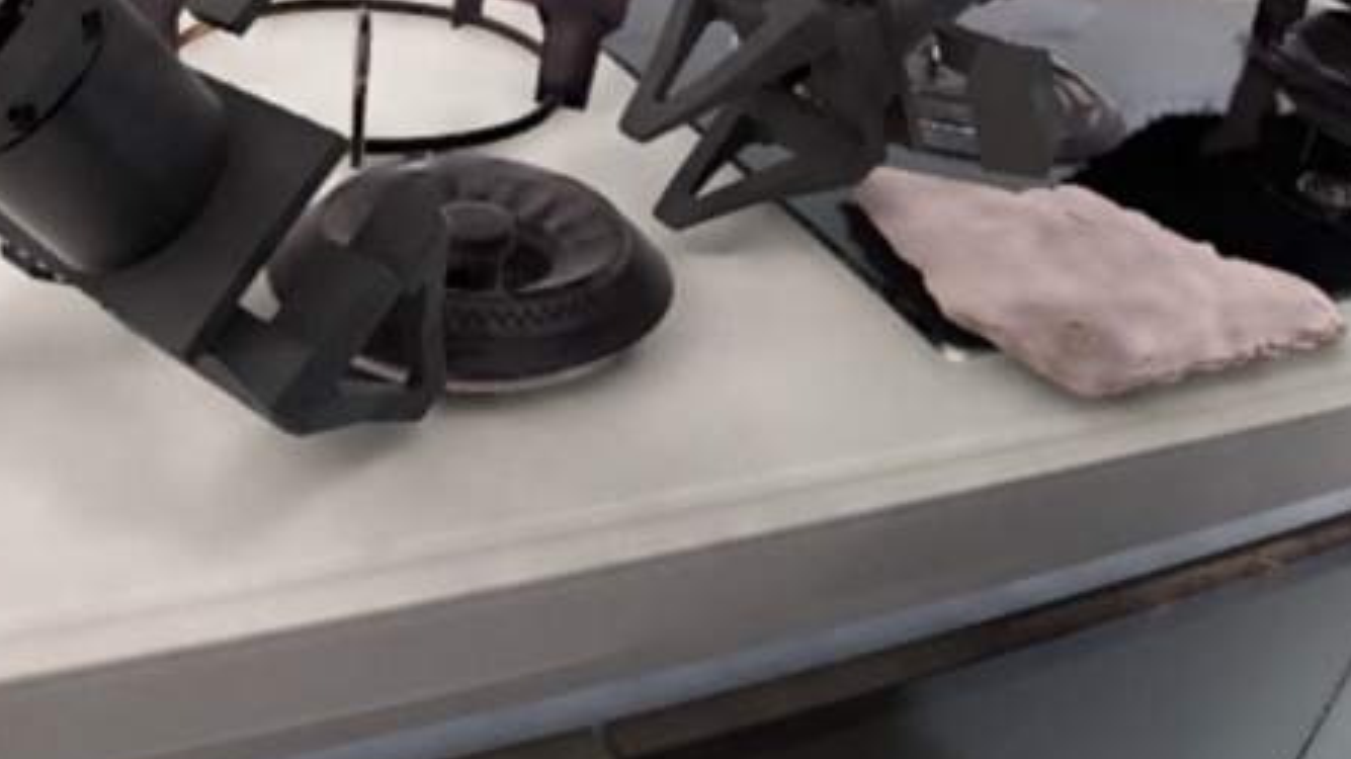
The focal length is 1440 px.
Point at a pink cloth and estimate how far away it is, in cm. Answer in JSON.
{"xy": [1045, 253], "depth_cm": 51.4}
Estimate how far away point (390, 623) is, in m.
0.363
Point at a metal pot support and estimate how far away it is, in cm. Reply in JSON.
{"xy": [599, 7], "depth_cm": 61.8}
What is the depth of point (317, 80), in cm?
64.5
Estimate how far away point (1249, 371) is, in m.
0.529
